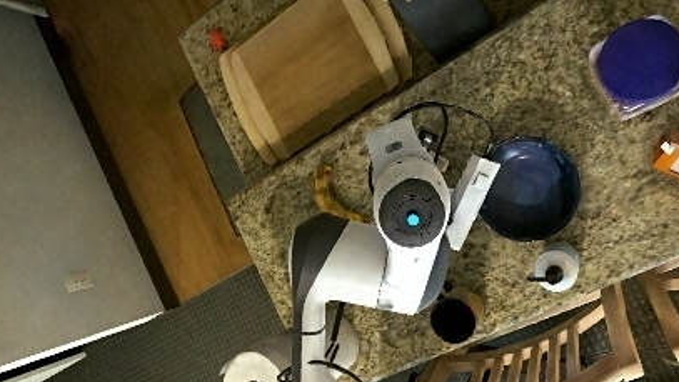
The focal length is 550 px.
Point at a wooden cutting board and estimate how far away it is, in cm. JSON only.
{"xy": [329, 55], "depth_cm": 121.9}
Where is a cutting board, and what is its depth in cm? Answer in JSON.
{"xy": [269, 157], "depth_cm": 131.7}
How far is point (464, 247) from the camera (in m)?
1.059
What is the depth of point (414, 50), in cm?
118.1
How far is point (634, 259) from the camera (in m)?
0.950
